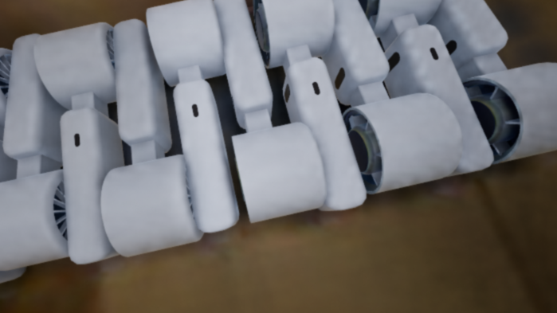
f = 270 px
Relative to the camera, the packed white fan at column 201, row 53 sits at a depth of 17.6 centimetres.
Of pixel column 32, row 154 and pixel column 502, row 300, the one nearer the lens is pixel column 32, row 154.
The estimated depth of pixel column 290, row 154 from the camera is 15.0 centimetres.
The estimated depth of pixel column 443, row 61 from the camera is 18.8 centimetres.
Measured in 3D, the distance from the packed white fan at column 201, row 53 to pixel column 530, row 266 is 25.7 centimetres.
